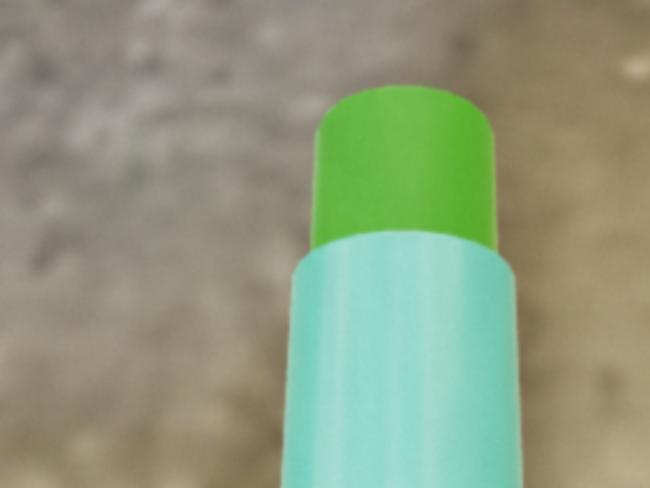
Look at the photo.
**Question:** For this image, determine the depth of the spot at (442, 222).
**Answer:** around 0.113 metres

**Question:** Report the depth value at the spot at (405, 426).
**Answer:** around 0.102 metres

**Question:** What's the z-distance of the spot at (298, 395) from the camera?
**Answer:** around 0.109 metres

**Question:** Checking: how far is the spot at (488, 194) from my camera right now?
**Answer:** around 0.119 metres

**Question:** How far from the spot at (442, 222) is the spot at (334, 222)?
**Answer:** around 0.011 metres

